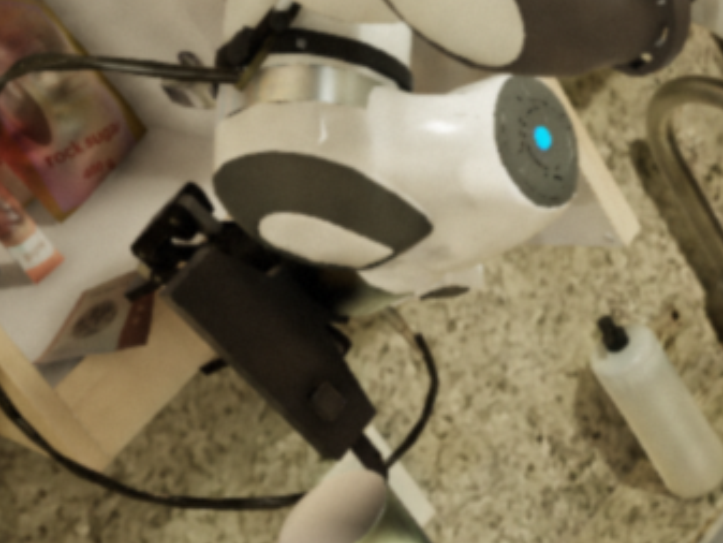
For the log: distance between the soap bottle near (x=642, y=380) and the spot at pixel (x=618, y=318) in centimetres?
about 13.8 cm
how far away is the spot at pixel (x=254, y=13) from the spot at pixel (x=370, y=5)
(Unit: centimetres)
about 22.4 cm
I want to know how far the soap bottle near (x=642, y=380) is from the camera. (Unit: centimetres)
about 188.2 cm
